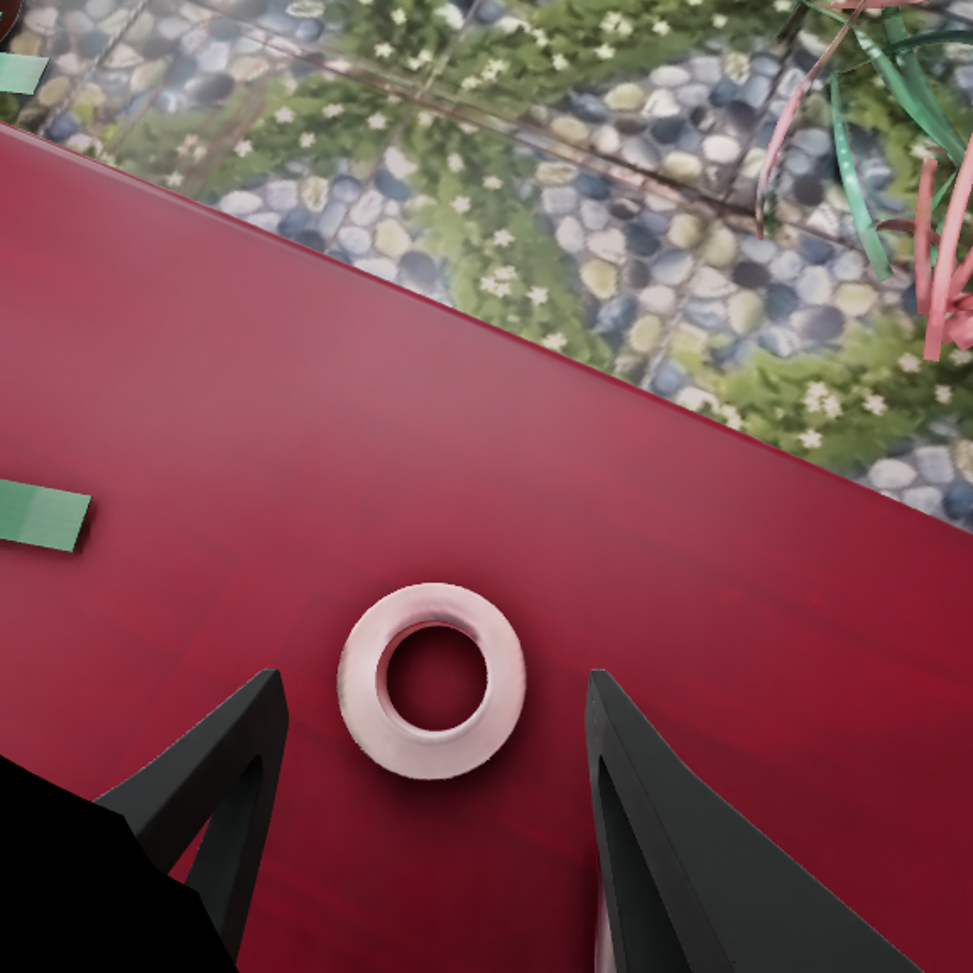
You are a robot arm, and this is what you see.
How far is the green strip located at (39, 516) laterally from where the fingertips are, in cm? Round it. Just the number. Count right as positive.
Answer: -11
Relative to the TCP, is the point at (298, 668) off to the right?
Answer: No.
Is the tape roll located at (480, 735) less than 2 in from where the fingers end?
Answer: Yes.
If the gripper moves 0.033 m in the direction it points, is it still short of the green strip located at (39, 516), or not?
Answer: Yes.
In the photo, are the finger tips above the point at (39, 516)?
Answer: No.
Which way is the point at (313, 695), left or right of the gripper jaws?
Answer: left
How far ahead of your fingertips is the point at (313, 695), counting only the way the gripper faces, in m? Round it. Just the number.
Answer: 0.03
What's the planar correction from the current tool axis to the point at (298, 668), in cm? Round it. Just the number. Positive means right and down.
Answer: (-4, 3)
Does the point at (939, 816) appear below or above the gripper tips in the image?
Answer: Below.
